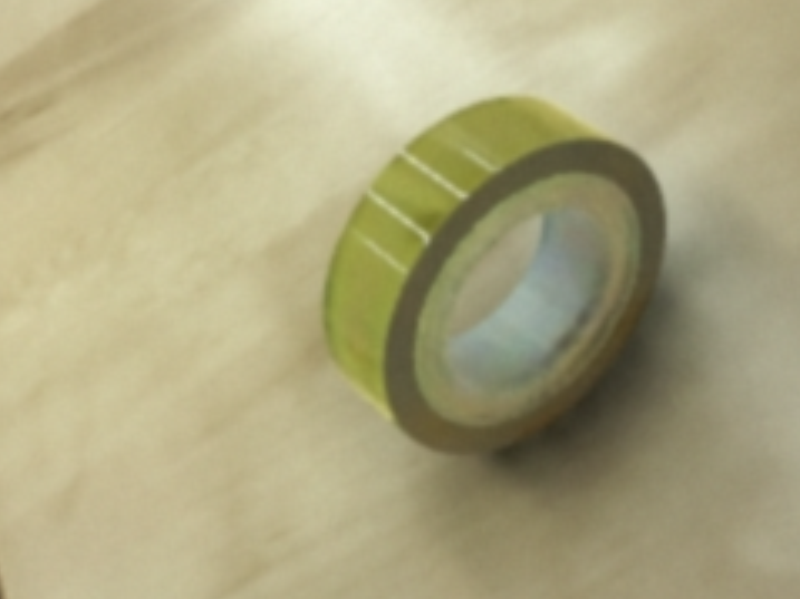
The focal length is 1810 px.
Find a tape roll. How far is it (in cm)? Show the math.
Location: (580, 182)
Endpoints: (393, 421), (591, 124)
Size in the image = sqrt((591 - 393)**2 + (421 - 124)**2) = 357 px
Actual size ~ 4.4 cm
Distance from the camera = focal length * actual size / size in the image = 1810 * 4.4 / 357 = 22.3 cm
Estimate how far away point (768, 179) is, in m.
0.248
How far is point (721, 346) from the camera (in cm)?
23.7
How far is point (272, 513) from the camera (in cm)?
25.8
